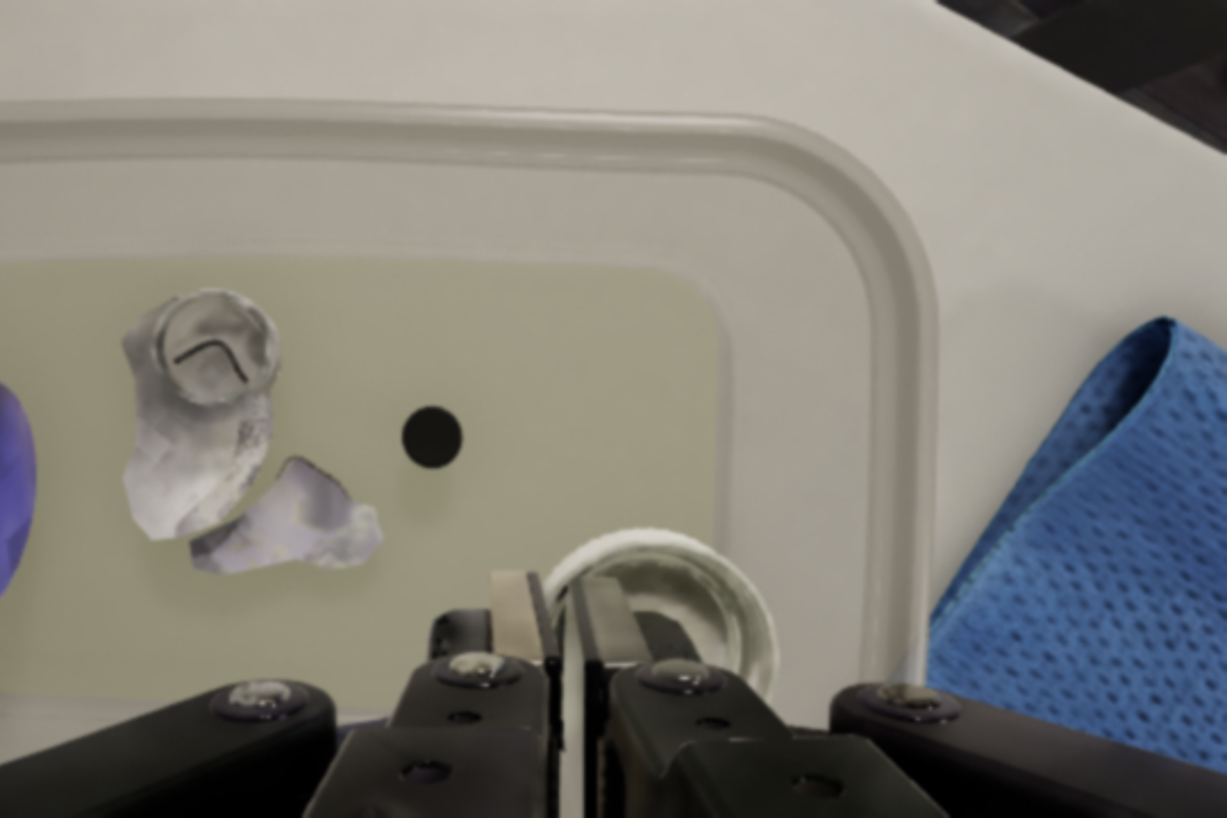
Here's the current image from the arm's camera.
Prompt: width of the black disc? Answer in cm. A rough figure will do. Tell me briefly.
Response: About 1 cm, judging by the image.

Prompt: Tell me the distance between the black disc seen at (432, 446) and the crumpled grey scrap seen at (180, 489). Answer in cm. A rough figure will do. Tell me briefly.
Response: The distance is about 4 cm.

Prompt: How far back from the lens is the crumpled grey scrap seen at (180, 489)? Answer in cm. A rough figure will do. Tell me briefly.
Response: I'd estimate 17 cm.

